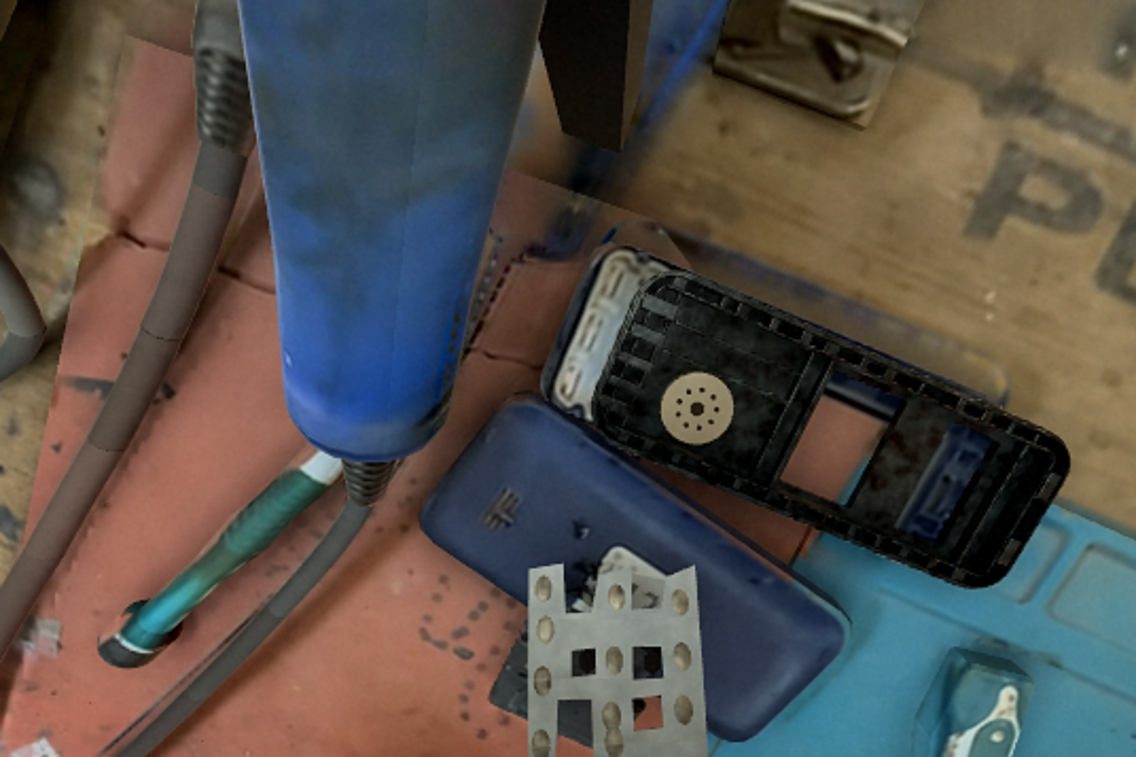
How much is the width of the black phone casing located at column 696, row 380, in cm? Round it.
About 4 cm

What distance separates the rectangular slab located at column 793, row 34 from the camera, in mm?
About 117 mm

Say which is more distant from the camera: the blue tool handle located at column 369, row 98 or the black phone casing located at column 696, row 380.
The black phone casing

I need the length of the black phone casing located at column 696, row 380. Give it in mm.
About 112 mm

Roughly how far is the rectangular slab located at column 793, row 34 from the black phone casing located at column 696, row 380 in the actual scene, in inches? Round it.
About 3 in

